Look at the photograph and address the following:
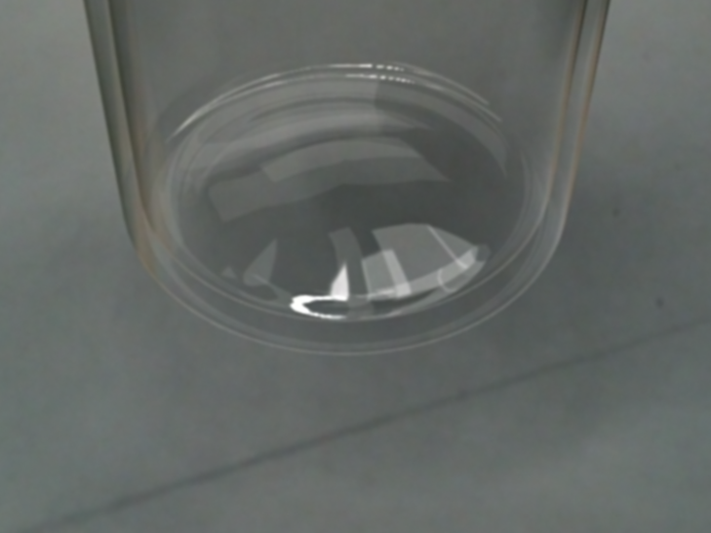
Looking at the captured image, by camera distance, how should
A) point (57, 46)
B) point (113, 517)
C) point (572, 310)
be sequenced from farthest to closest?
point (57, 46), point (572, 310), point (113, 517)

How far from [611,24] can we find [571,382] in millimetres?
96

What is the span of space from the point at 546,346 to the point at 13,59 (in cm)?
12.2

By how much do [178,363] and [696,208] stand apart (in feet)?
0.301

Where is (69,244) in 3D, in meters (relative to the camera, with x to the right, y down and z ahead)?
(-0.048, -0.004, 0.180)

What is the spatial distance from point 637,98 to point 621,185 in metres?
0.026

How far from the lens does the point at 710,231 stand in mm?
183

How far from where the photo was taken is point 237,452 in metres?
0.152

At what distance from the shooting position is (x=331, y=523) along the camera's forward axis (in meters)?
0.144

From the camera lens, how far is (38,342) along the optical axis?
0.165 metres

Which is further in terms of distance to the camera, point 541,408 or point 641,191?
point 641,191

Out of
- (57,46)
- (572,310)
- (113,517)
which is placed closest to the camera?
(113,517)

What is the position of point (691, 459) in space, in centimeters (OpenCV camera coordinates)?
(4.6, 2.7, 15.2)

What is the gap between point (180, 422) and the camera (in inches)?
6.10

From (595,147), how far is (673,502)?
0.074 meters

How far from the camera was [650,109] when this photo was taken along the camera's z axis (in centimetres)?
20.6

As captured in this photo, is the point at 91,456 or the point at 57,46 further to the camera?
the point at 57,46

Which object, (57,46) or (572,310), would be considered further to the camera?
(57,46)

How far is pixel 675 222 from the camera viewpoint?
0.606 feet

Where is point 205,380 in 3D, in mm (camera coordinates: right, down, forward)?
(-22, 17, 160)

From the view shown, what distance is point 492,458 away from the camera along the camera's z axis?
15.2 centimetres

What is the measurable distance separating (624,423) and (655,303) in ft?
0.081

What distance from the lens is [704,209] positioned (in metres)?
0.187
